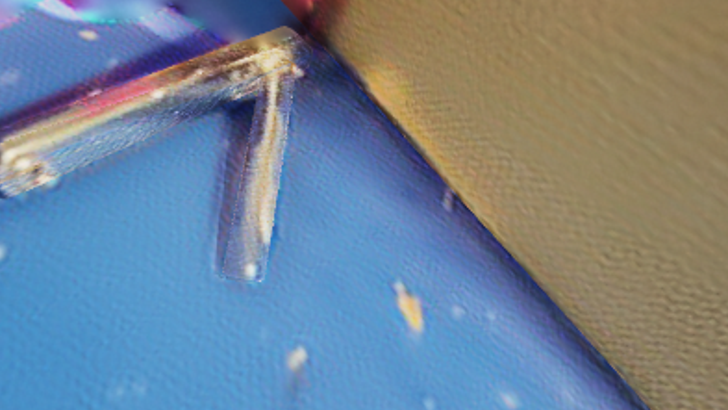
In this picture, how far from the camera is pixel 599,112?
Looks like 95 millimetres.

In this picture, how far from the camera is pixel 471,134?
Looks like 118 millimetres.

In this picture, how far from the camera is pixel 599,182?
Looks like 101 millimetres.

